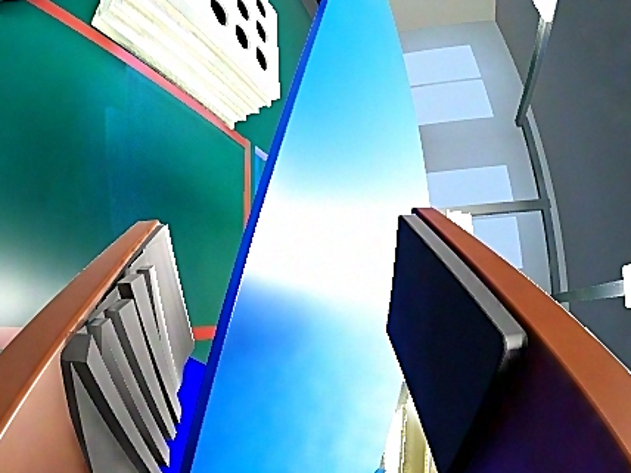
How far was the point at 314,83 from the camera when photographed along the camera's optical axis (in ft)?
0.279

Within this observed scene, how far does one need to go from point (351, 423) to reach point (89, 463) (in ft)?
0.507

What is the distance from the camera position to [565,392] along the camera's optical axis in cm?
2.3

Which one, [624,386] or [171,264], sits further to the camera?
[171,264]

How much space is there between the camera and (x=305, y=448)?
10.3cm

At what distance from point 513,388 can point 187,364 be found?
0.397 ft

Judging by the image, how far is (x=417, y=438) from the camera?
1.766ft

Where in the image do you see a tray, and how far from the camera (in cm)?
[229,117], 59.9 cm

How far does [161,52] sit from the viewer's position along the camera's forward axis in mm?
409

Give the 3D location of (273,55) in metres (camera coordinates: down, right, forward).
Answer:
(-0.336, -0.070, 0.596)

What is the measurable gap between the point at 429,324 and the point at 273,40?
2.254ft

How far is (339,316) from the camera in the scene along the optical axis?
0.117 metres

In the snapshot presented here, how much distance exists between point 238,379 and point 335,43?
3.72 inches

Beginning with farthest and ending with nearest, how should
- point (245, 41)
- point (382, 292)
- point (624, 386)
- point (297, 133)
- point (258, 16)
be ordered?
point (258, 16) → point (245, 41) → point (382, 292) → point (297, 133) → point (624, 386)

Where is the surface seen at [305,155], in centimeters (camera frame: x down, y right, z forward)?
(-1.9, -0.2, 8.3)

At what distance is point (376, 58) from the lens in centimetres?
14.1

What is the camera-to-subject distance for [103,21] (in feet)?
1.088

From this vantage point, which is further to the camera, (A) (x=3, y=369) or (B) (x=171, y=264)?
(B) (x=171, y=264)
